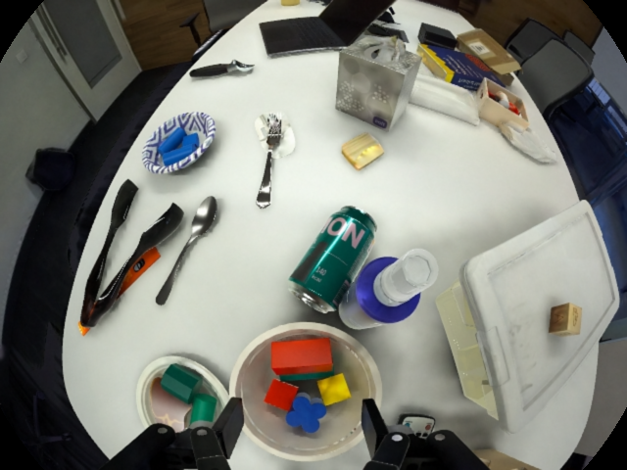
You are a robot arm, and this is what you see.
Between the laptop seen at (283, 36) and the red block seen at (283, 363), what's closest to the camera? red block
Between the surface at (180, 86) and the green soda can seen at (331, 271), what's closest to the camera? green soda can seen at (331, 271)
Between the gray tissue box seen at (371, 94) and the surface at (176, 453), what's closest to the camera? surface at (176, 453)
